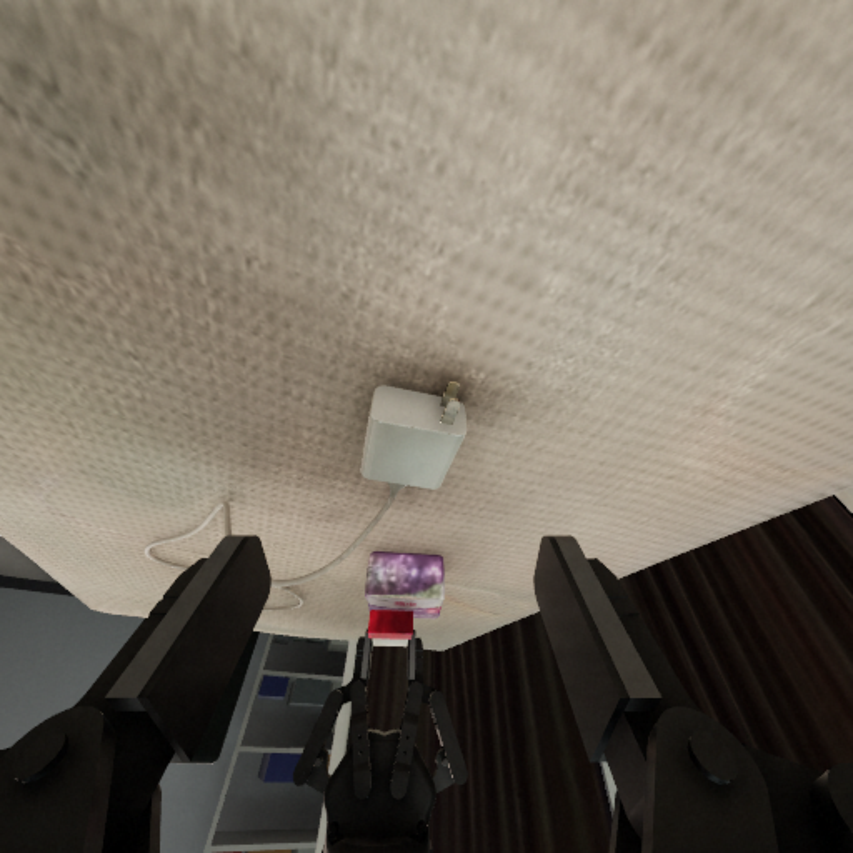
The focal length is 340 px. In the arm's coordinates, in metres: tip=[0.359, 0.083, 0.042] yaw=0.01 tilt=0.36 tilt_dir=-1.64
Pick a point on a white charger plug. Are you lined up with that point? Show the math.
White charger plug: at (412, 452)
Going straight down, the gripper lands at: (418, 345)
Error right in the image ~ -0.002 m
Error up in the image ~ -0.047 m
Image right, in the arm's axes = (cos(yaw), sin(yaw)) = (cos(0.01), sin(0.01)) = (1.000, 0.010)
Image up, in the arm's axes = (-sin(yaw), cos(yaw)) = (-0.010, 1.000)
Move = error right * image right + error up * image up = -0.002 * (1.000, 0.010) + (-0.047) * (-0.010, 1.000) = (-0.002, -0.047) m
New position = tip + move = (0.359, 0.083) + (-0.002, -0.047) = (0.357, 0.036) m
Length of the move = sqrt((-0.002)**2 + (-0.047)**2) = 0.047 m
Lined up (within 0.02 m)? 0.047 >= 0.02, so no
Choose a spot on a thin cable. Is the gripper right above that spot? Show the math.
Thin cable: at (364, 533)
Going straight down, the gripper lands at: (418, 345)
Error right in the image ~ -0.039 m
Error up in the image ~ -0.134 m
Image right, in the arm's axes = (cos(yaw), sin(yaw)) = (cos(0.01), sin(0.01)) = (1.000, 0.010)
Image up, in the arm's axes = (-sin(yaw), cos(yaw)) = (-0.010, 1.000)
Move = error right * image right + error up * image up = -0.039 * (1.000, 0.010) + (-0.134) * (-0.010, 1.000) = (-0.038, -0.134) m
New position = tip + move = (0.359, 0.083) + (-0.038, -0.134) = (0.321, -0.051) m
Length of the move = sqrt((-0.038)**2 + (-0.134)**2) = 0.139 m
Lined up (within 0.02 m)? 0.139 >= 0.02, so no
